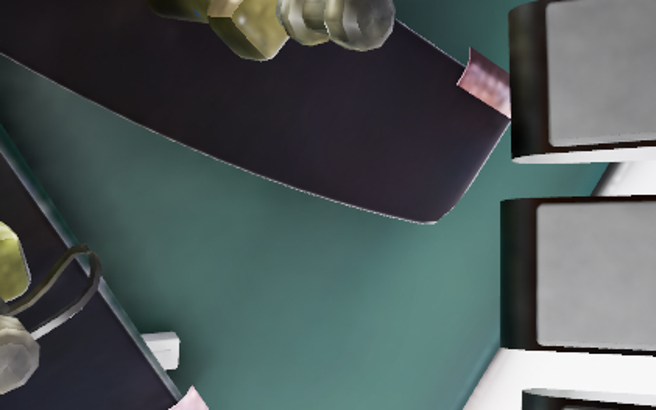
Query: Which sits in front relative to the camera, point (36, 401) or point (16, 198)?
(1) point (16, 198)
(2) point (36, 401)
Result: (1)
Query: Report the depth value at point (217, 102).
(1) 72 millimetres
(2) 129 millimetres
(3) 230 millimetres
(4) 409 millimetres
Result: (3)
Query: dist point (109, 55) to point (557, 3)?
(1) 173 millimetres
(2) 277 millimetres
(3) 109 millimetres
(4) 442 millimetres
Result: (3)
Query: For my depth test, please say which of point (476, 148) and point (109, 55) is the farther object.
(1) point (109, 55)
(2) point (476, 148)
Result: (2)
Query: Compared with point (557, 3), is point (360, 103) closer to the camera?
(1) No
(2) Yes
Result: (1)
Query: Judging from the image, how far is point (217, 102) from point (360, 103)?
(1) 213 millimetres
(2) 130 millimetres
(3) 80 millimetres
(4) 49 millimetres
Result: (4)
